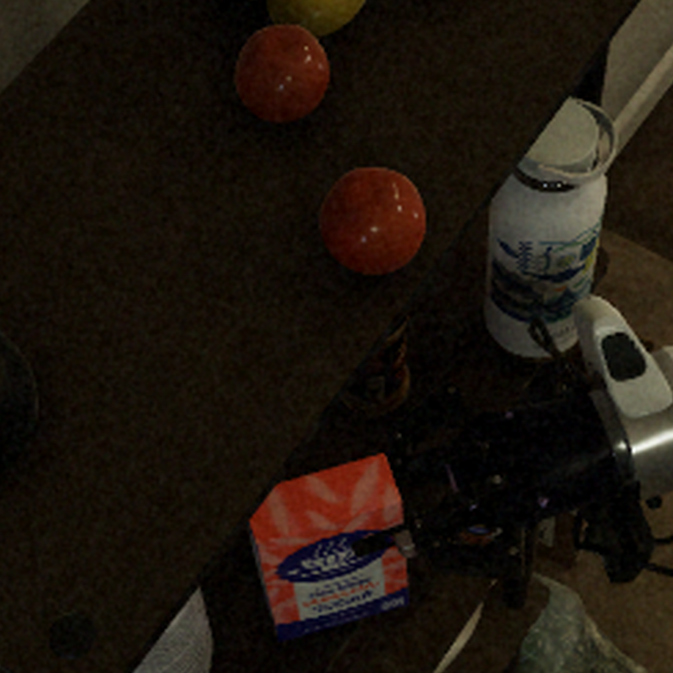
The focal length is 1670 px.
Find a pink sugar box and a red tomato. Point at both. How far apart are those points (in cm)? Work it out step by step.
Pink sugar box: pixel (317, 512), depth: about 103.7 cm
Red tomato: pixel (292, 61), depth: about 96.1 cm
Offset across the image: about 27.3 cm
Depth offset = 103.7 - 96.1 = 7.6 cm
Total distance = sqrt(offset across the image^2 + depth offset^2) = sqrt(27.3^2 + 7.6^2) = 28.3 cm
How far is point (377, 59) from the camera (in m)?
1.023
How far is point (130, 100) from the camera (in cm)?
102.8
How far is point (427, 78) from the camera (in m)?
1.010
